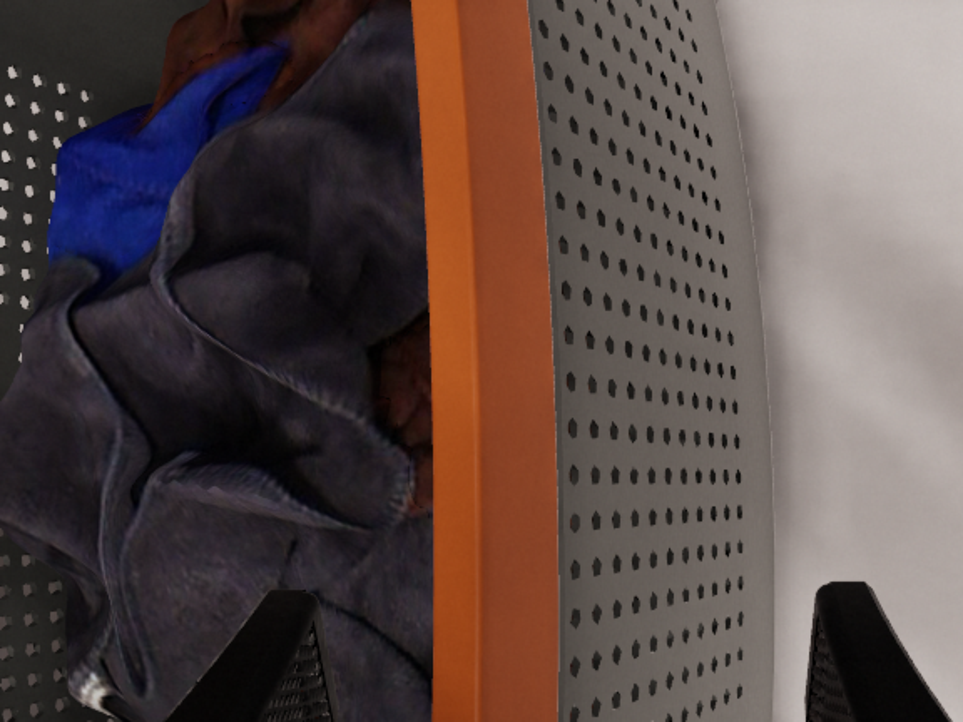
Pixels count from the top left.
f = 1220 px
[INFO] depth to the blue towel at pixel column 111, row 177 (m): 0.399
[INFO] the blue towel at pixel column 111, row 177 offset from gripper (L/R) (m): 0.165 left
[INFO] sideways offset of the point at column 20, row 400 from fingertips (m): 0.185 left
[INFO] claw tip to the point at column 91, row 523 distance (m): 0.279
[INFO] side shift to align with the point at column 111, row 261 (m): 0.164 left
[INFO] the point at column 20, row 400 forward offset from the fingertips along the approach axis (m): 0.208
